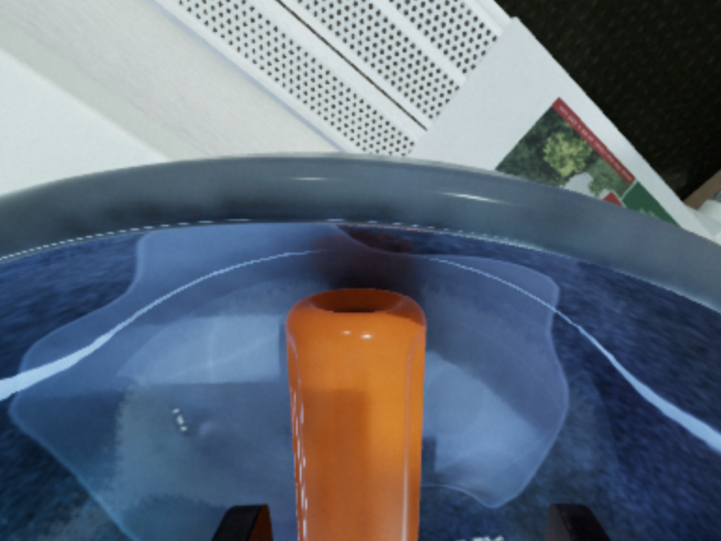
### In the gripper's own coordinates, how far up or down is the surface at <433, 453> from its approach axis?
Down: 0.025 meters.

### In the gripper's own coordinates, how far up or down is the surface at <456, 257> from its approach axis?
Up: 0.052 meters.

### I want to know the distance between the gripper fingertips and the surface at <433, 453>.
0.062 meters.

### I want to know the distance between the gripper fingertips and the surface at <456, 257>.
0.056 meters.

